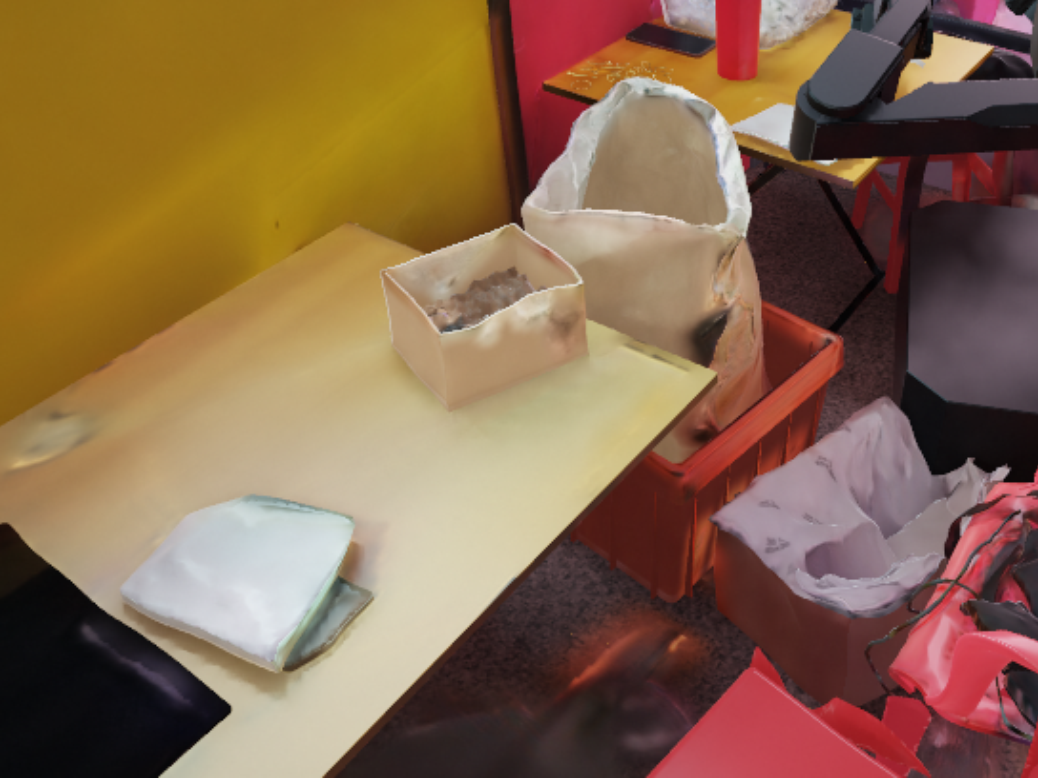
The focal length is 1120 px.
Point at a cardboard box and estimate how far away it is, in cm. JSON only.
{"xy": [491, 370], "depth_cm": 126.1}
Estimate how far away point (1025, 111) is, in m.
1.462
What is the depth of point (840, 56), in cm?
148.5
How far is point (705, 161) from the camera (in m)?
1.668
